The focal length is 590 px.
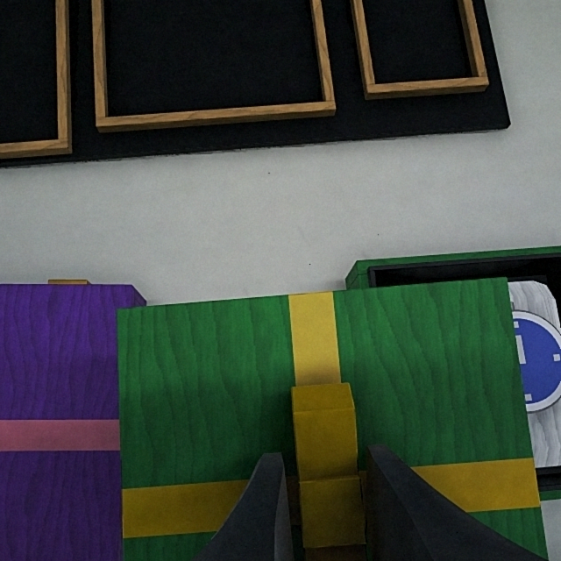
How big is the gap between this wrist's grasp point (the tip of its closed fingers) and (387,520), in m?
0.021

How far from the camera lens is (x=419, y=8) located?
0.271 metres

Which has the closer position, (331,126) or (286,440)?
(286,440)

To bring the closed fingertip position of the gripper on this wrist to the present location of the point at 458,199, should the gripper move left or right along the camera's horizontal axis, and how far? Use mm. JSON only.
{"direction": "right", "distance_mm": 68}

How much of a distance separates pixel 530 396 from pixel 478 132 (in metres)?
0.130

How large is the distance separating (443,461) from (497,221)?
0.507 ft

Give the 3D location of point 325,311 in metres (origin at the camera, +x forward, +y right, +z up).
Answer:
(0.133, 0.010, -0.007)

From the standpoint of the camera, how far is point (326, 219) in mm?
251

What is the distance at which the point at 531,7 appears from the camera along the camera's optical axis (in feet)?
0.920

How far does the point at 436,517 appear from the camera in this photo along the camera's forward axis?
8.3cm

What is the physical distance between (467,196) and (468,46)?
7.0cm

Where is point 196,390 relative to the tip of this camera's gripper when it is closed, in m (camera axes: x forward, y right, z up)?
(0.012, -0.028, 0.018)

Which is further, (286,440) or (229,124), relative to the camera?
(229,124)

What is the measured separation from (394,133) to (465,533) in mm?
204

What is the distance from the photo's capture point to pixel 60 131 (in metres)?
0.243

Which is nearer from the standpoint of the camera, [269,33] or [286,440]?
[286,440]

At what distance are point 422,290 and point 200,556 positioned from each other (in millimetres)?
78

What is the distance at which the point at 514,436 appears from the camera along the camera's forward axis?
127mm

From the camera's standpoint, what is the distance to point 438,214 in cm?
25.4

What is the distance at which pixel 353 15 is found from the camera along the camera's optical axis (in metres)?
0.266

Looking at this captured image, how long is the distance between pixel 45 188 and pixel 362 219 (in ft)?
0.443

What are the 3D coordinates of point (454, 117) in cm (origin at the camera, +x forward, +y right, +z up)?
(25.9, 7.6, 7.2)

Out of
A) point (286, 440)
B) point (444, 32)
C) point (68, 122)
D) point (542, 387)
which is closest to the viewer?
point (286, 440)

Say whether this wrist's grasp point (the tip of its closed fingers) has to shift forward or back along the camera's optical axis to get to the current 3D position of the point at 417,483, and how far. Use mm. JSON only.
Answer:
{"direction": "back", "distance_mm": 24}

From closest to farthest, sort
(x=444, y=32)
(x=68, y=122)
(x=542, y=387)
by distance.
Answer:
(x=542, y=387) → (x=68, y=122) → (x=444, y=32)

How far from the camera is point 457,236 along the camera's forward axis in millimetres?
252

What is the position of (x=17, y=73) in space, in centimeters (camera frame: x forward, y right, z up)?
(25.5, -11.4, 9.0)
